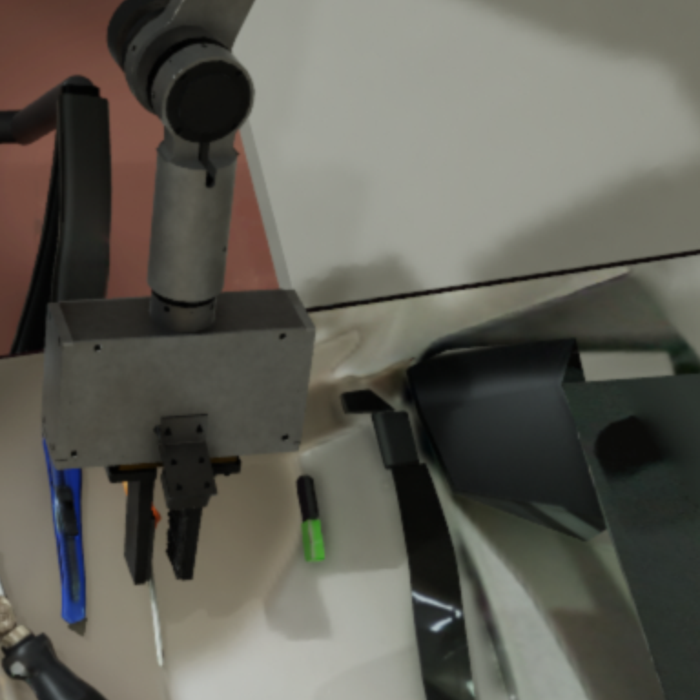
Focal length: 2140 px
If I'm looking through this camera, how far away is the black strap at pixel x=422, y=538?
approx. 1.35 m
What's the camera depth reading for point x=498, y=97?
approx. 1.47 m
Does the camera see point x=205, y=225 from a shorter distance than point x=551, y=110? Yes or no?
yes
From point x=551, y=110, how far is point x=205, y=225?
approx. 0.43 m
